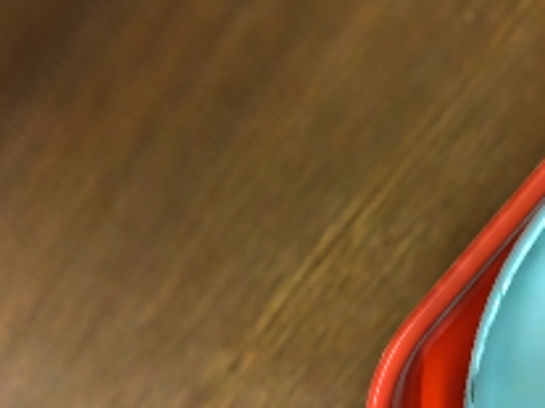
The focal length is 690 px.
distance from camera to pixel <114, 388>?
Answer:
About 189 millimeters from the camera.
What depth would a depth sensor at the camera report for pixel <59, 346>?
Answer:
It's roughly 185 millimeters from the lens.
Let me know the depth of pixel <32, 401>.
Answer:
It's 188 millimeters away.
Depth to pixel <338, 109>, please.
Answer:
I'd estimate 176 millimeters.
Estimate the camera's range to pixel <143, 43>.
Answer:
170 millimeters from the camera.
